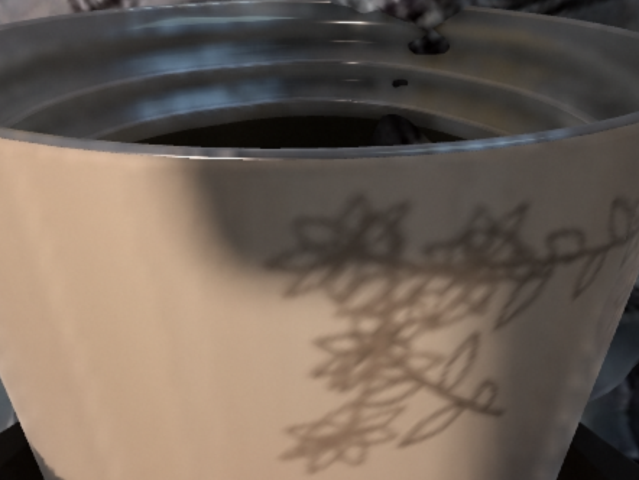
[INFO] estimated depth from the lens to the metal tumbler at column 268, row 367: 3.9 centimeters
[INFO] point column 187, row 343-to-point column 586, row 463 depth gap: 4.3 centimeters
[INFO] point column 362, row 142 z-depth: 11.6 centimeters
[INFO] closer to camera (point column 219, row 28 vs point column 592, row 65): point column 592, row 65
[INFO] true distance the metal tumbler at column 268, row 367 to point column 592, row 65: 6.2 centimeters
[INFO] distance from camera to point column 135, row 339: 4.0 centimeters
